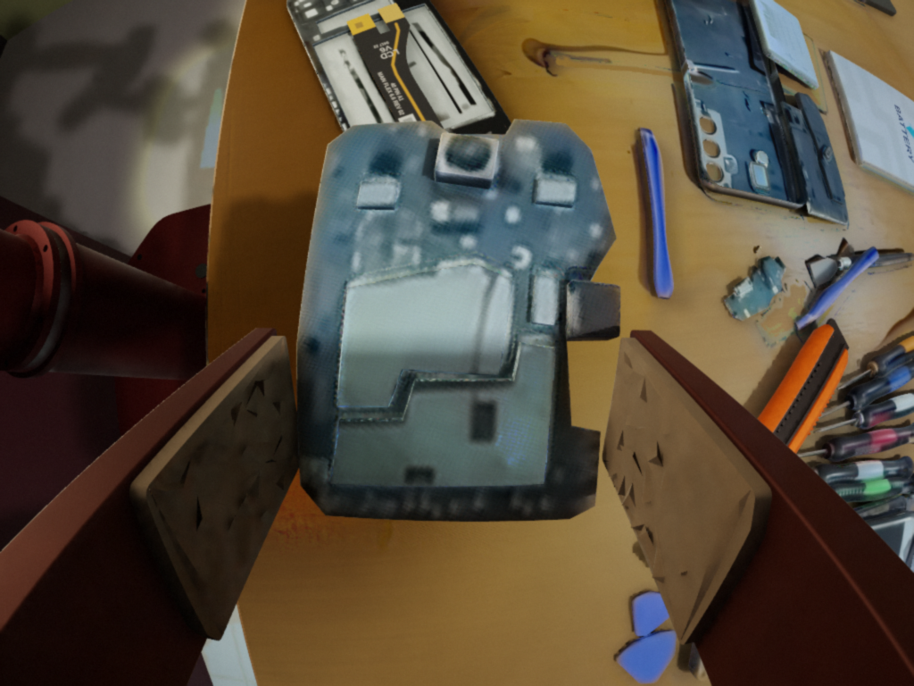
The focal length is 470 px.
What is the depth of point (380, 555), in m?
0.191
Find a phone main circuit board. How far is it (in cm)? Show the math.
Pixel: (399, 238)
Edge pixels: (299, 320), (620, 320)
Span in the image = 620 − 299 = 321 px
Actual span ≈ 5.2 cm
Distance = focal length × actual span / span in the image = 470 × 5.2 / 321 = 7.6 cm
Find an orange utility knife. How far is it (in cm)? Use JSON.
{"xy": [800, 403], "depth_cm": 18.6}
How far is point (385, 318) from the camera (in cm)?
7.2
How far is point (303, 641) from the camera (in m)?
0.185
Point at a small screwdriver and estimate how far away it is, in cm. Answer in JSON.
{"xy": [885, 442], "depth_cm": 18.8}
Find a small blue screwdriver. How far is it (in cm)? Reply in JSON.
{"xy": [874, 389], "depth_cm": 19.2}
